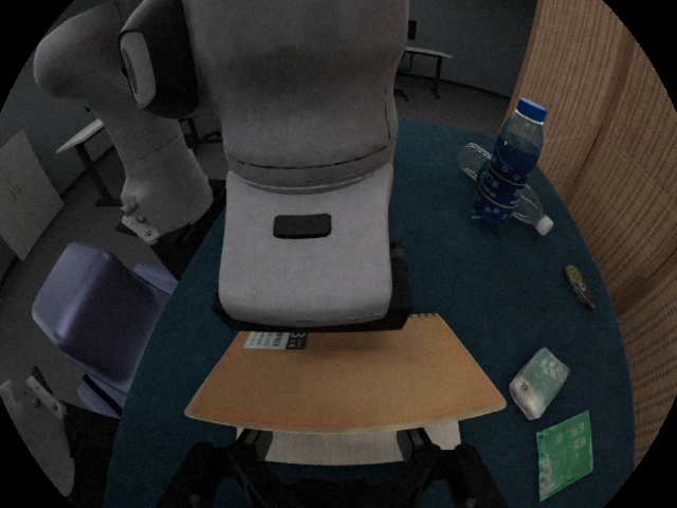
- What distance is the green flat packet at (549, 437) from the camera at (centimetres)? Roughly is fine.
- 15 centimetres
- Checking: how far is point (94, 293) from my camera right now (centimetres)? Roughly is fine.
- 28 centimetres
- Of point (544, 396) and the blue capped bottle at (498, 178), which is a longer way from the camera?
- The blue capped bottle at (498, 178)
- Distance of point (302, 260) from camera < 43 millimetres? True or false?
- False
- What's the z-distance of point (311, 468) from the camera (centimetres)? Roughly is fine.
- 17 centimetres
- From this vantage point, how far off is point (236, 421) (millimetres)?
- 121 millimetres
